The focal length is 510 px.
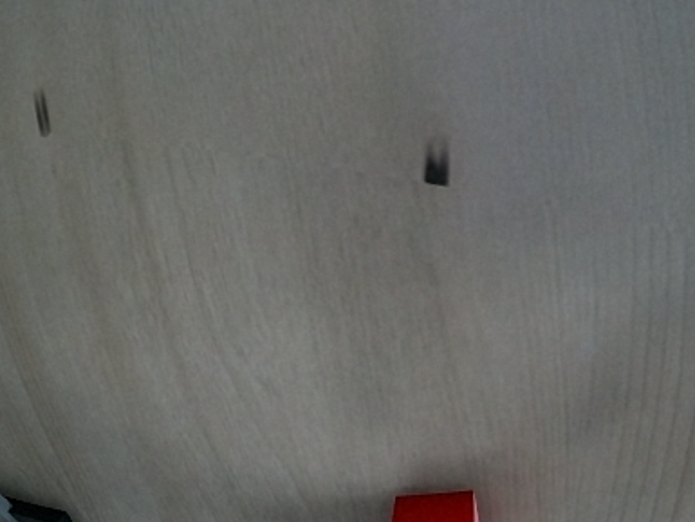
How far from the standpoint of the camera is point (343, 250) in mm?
152

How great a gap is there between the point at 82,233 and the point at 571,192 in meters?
0.166

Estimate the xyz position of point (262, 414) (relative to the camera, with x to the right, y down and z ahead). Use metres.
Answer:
(-0.032, 0.055, 0.178)

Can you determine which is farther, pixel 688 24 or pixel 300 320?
pixel 300 320

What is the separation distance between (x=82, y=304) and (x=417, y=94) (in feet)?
0.479

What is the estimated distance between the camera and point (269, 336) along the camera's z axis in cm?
16.7

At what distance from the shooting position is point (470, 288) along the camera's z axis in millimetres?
147

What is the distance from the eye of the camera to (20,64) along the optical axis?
0.157m

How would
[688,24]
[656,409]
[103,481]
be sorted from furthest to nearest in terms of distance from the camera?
[103,481] → [656,409] → [688,24]

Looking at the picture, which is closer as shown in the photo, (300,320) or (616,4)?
(616,4)

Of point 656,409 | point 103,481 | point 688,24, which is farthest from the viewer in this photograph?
point 103,481

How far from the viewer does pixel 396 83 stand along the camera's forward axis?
0.439 feet

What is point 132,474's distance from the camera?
0.680 feet

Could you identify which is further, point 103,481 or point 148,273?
point 103,481

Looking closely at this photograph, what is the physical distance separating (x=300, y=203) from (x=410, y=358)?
5.9cm

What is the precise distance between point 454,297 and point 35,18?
18.0cm

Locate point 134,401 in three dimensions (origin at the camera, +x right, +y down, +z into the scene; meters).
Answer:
(-0.089, 0.056, 0.191)

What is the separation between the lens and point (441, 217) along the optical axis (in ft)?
0.468

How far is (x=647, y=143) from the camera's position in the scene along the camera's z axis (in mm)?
123

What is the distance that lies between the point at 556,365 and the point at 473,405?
31mm

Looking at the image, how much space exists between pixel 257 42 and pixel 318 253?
0.066 metres

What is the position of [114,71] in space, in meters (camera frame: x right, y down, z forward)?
(-0.079, -0.062, 0.150)

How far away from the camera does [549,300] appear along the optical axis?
0.143 metres
